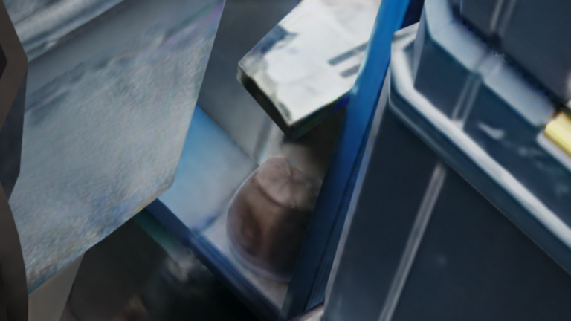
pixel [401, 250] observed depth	708mm.
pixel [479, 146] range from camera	621mm.
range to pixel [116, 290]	1230mm.
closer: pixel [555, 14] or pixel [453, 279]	Pixel [555, 14].
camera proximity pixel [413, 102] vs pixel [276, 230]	Pixel [413, 102].
